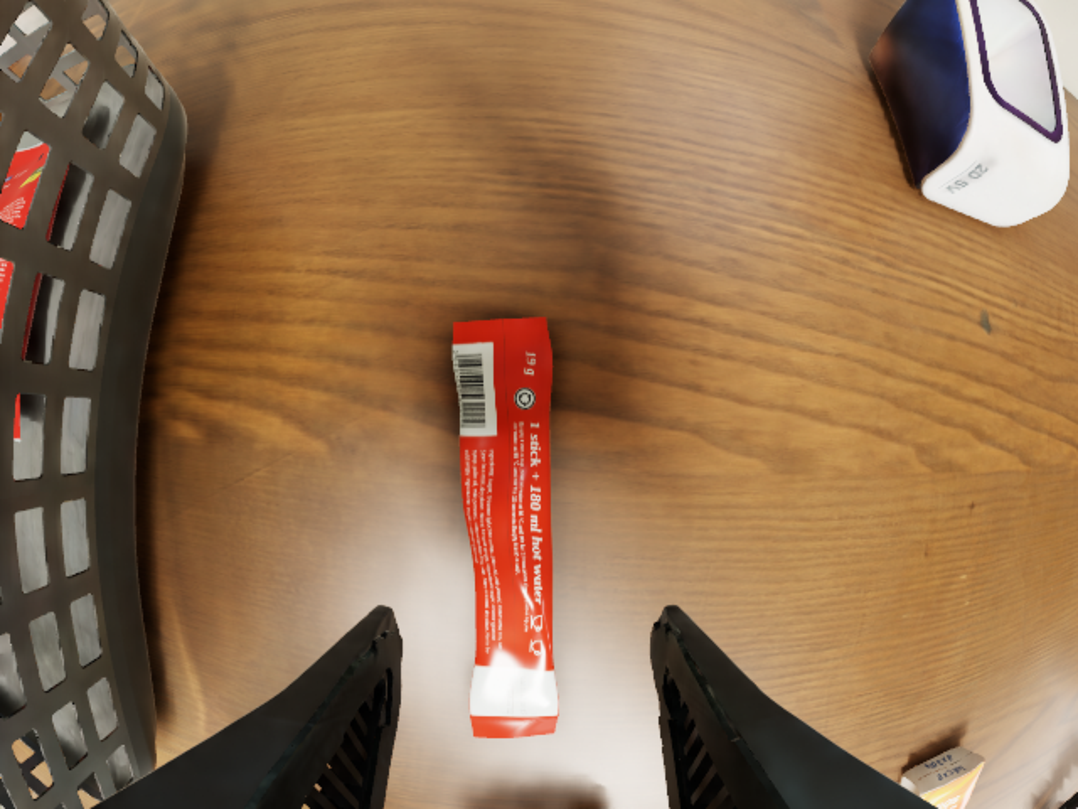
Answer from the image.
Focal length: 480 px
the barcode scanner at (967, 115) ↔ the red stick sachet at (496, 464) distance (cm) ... 24.2
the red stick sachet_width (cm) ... 2.8
